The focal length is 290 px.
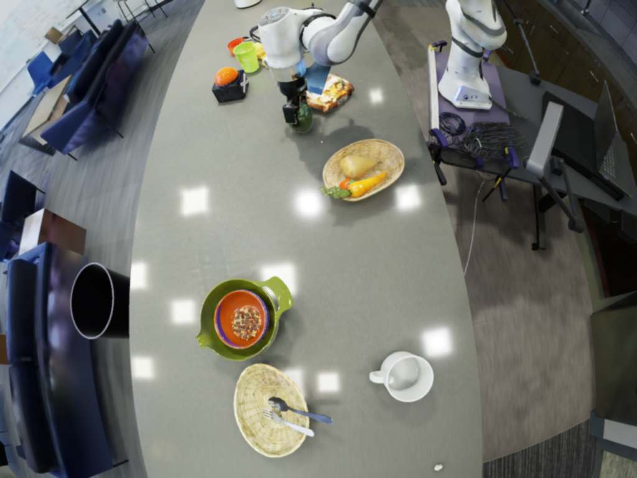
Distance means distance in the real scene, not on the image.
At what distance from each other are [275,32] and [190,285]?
0.67 m

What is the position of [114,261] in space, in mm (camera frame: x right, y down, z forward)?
(-1606, 178, 1845)

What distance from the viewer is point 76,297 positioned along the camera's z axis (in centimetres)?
106.2

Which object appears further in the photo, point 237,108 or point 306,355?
point 237,108

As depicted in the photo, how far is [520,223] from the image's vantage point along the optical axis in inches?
61.34

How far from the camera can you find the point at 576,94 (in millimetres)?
906

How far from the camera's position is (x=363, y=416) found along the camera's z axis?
578 millimetres

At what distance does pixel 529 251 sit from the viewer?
1494mm

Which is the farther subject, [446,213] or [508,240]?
[508,240]

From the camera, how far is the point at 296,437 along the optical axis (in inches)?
21.26

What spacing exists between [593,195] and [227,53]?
1.67 metres

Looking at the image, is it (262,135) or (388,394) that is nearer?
(388,394)

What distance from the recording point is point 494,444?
1159 mm

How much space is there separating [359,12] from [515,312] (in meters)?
1.71

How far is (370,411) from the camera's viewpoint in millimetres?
579

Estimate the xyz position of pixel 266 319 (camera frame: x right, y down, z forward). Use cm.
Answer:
(-11.4, 17.7, 60.5)

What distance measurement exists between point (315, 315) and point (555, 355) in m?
1.71

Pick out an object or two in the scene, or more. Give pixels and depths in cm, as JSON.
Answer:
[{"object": "orange carrot", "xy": [360, 187], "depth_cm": 68.5}, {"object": "red dish", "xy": [232, 300], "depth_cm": 66.4}, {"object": "green cup", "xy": [245, 56], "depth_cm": 89.0}, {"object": "white mug", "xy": [409, 379], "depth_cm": 58.6}, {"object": "black box", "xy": [224, 84], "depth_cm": 86.0}, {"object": "mixed grains", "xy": [246, 320], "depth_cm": 65.1}]
